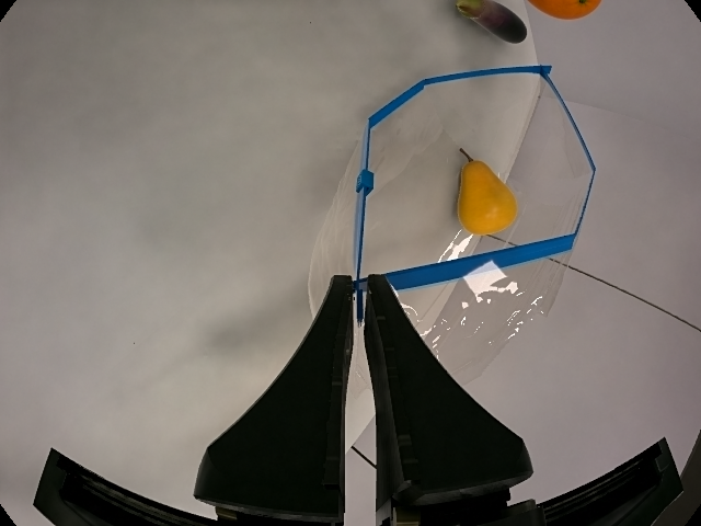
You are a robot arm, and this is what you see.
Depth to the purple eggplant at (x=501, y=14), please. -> 216 millimeters
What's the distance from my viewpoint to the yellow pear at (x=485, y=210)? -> 286 millimeters
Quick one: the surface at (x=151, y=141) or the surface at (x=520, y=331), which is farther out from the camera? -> the surface at (x=520, y=331)
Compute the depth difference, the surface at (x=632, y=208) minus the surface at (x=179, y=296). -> 165 millimeters
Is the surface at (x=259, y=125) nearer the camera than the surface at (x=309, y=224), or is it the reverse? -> the surface at (x=259, y=125)
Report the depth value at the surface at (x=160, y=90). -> 104 millimeters
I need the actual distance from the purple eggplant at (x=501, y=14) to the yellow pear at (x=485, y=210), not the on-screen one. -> 238 millimeters
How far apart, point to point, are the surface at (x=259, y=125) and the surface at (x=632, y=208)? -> 539 millimeters
